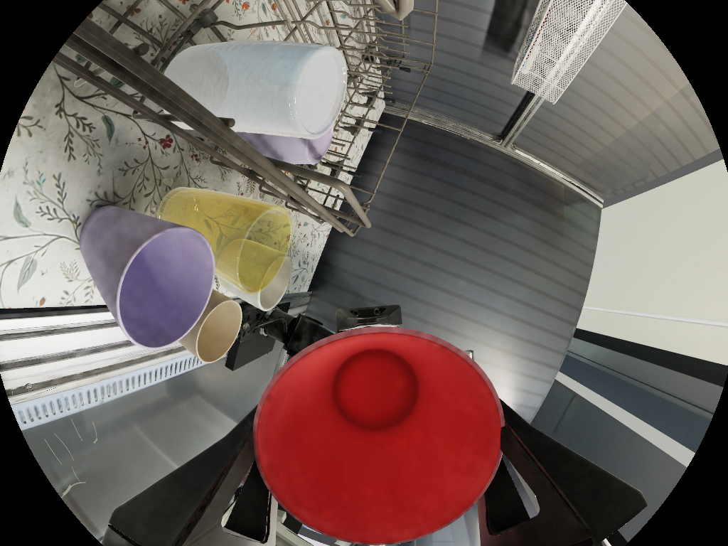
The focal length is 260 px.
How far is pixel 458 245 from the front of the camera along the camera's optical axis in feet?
2.572

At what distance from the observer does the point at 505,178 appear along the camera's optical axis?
770 mm

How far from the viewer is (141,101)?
11.6cm

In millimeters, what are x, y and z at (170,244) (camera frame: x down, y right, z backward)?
(-23, -161, -175)

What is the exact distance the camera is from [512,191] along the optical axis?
30.07 inches

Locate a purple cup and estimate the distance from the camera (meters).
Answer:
[137,282], 0.171 meters

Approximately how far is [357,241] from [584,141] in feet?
2.672

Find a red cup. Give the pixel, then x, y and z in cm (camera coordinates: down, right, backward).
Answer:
(362, 412), at (9.2, -0.1, -15.5)

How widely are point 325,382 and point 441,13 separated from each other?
0.727 m

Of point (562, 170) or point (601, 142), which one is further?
point (562, 170)

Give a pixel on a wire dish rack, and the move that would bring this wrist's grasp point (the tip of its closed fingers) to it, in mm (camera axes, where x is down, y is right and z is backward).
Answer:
(173, 93), offset (-121, -79, 30)

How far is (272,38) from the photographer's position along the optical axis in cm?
23.3

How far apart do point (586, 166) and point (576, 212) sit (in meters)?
0.182

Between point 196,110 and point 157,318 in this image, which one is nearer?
point 196,110

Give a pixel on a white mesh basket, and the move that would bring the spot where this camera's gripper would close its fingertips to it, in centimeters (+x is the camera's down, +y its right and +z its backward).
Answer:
(519, 70), offset (-45.2, 30.1, -24.3)

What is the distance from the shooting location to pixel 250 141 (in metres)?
0.214

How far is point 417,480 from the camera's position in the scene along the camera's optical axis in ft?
0.286

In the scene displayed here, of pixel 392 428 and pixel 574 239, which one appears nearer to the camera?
pixel 392 428

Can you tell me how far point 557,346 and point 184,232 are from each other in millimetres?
1012

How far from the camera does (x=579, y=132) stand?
1.636 ft

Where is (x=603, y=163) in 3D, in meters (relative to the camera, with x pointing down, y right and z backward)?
(-0.355, 0.773, -0.532)
